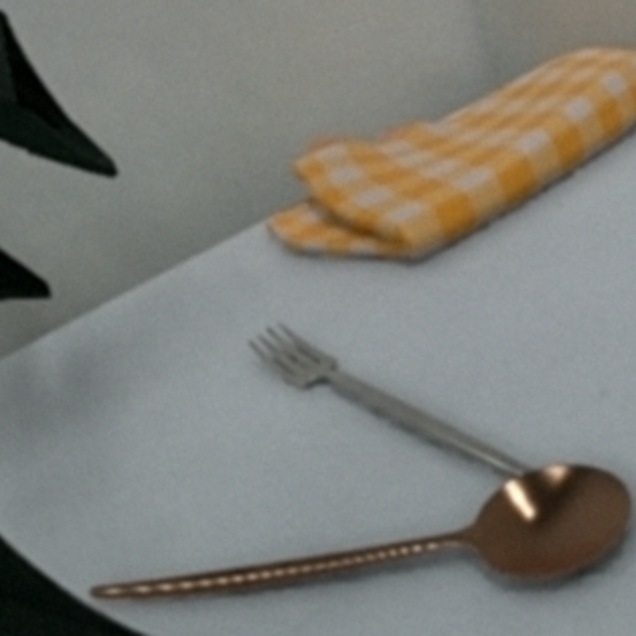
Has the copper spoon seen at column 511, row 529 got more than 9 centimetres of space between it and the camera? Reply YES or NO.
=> YES
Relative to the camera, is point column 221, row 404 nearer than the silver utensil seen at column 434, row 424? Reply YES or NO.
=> NO
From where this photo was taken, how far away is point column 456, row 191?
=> 44.7 centimetres
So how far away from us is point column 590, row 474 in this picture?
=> 22.3 centimetres
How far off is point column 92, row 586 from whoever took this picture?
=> 29.0 centimetres
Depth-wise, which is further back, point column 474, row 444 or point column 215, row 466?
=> point column 215, row 466
